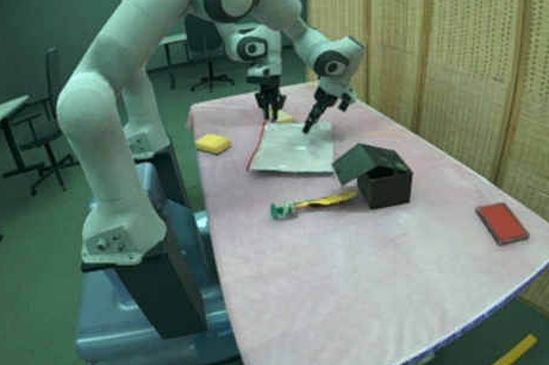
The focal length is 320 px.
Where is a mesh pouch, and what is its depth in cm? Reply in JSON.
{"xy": [295, 149], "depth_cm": 98.2}
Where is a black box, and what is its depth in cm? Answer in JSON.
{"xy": [375, 172], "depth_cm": 80.8}
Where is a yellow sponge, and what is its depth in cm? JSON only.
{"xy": [211, 145], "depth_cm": 98.1}
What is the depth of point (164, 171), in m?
1.043
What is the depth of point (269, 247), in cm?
62.4
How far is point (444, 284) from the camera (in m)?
0.509
